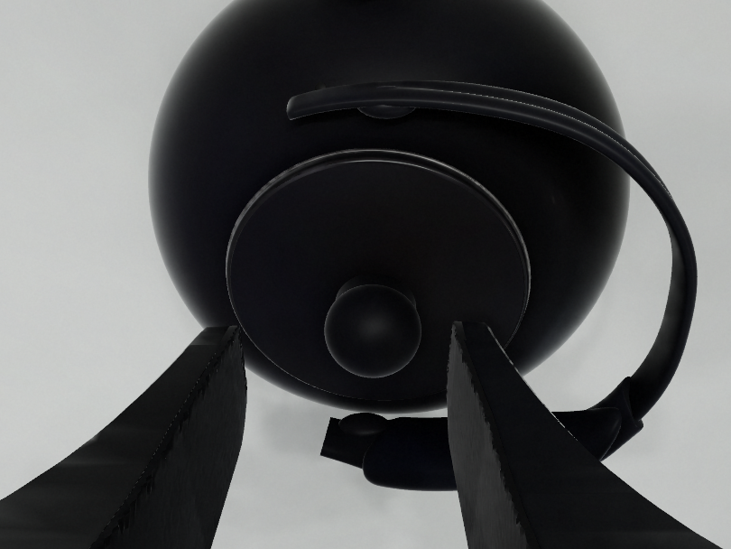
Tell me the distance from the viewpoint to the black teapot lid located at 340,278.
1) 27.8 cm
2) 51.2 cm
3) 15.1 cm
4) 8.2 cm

3)

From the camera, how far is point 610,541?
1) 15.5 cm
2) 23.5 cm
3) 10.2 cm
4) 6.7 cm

4)

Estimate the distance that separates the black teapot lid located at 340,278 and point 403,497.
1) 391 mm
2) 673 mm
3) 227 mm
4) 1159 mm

3)

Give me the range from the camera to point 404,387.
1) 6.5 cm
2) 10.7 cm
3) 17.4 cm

3)

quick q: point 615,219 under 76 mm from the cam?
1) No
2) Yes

1)

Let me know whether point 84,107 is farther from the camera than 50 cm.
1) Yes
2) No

2)

